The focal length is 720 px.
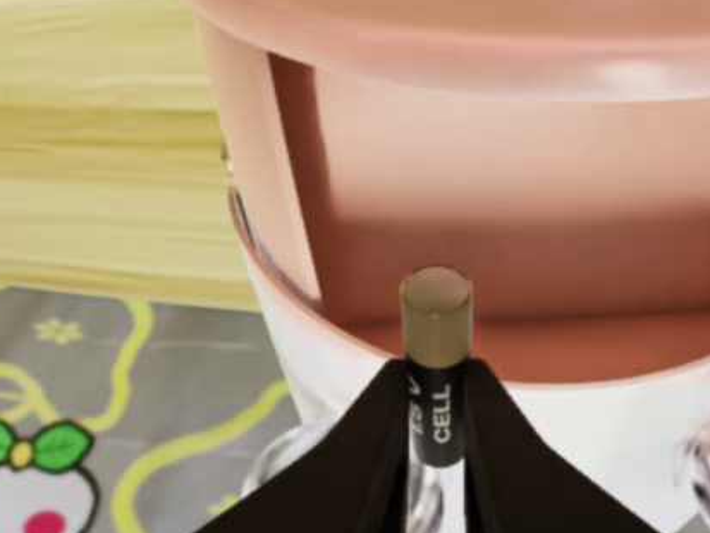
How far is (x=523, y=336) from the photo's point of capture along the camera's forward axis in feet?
0.879

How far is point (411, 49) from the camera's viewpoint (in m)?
0.117

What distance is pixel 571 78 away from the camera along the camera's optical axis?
11.1 centimetres

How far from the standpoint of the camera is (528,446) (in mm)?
79

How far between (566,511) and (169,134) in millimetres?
421

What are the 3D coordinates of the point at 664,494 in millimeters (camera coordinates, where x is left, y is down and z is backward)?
(-108, 86, -237)

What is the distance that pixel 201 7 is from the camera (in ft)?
0.490

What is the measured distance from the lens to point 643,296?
0.257 metres

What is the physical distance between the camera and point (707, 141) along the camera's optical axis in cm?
20.2

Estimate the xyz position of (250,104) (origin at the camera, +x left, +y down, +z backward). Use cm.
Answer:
(2.5, -3.8, -16.7)

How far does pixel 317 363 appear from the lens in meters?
0.224

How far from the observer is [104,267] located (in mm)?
548

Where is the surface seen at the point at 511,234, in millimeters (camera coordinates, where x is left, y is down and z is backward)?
(-53, -10, -239)
